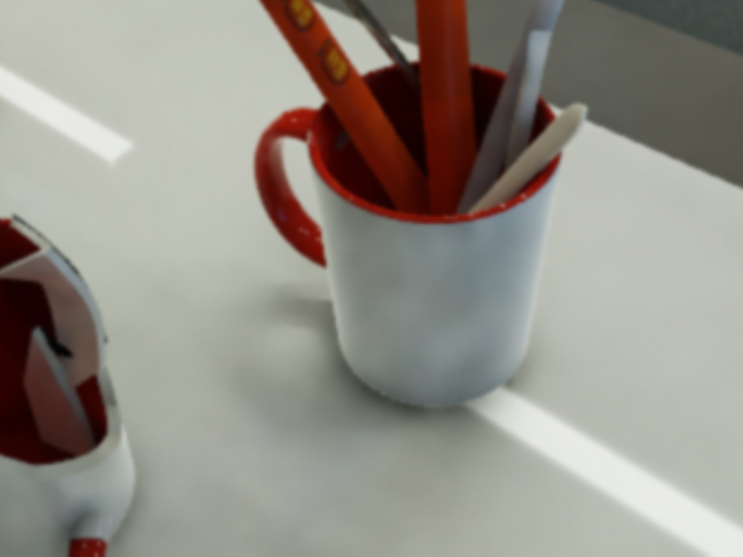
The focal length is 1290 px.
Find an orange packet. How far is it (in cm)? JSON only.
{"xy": [444, 94], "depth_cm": 48.1}
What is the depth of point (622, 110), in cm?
193.1
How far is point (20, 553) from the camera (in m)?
0.46
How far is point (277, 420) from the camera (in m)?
0.52
